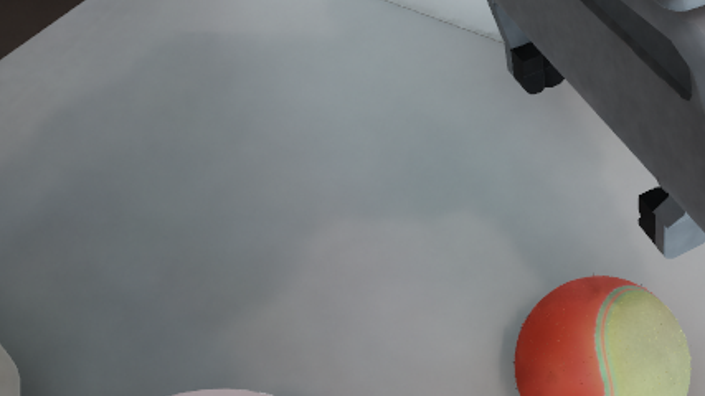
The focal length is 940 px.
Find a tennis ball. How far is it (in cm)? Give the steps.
Pixel: (616, 368)
Edges: (517, 344), (686, 344)
Size in pixels = 686 - 517 = 169 px
Physical size ≈ 6.1 cm
Depth = focal length · physical size / size in pixels = 940 · 6.1 / 169 = 33.9 cm
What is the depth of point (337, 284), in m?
0.43
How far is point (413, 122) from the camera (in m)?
0.50
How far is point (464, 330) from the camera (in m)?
0.41
